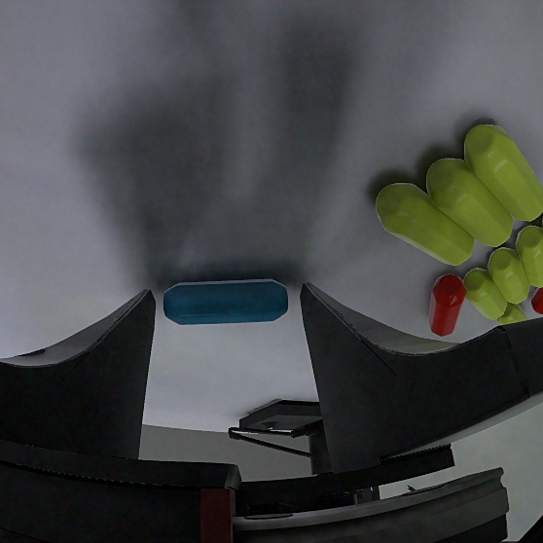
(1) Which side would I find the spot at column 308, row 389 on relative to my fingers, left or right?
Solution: Right
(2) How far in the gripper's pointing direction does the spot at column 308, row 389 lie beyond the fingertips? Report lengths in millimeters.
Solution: Around 5 mm
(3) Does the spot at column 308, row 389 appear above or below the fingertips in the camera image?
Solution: Below
